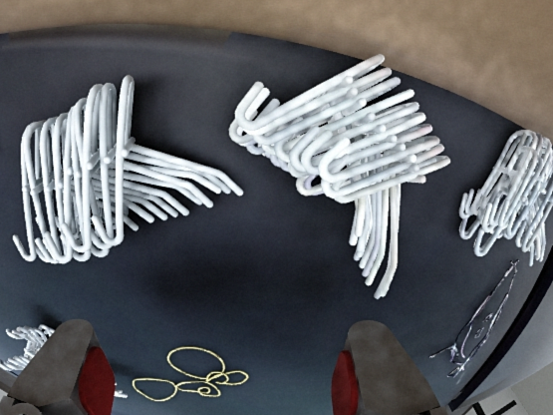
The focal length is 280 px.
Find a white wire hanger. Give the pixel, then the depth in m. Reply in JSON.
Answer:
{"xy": [109, 119], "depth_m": 0.103}

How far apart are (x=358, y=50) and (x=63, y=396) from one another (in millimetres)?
181

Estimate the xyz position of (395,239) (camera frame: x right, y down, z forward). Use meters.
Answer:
(0.057, 0.016, 0.126)

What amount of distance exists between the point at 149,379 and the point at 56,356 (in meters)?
0.150

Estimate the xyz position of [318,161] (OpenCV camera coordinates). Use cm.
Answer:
(1.5, -1.6, 9.9)

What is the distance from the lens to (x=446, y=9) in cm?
5.0

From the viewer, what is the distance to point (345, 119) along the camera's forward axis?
0.101 metres

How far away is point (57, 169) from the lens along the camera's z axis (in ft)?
0.315

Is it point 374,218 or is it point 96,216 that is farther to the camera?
point 374,218

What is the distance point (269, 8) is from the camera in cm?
7.9

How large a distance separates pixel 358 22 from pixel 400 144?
5.0 cm

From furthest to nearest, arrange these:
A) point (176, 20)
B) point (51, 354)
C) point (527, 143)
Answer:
point (527, 143) > point (176, 20) > point (51, 354)

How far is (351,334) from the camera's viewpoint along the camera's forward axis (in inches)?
4.17

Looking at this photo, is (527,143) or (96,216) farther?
(527,143)

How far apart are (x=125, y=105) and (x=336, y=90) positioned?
0.267 ft

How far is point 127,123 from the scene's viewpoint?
10.5 cm

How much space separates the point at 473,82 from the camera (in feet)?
0.330

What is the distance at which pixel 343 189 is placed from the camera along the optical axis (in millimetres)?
101
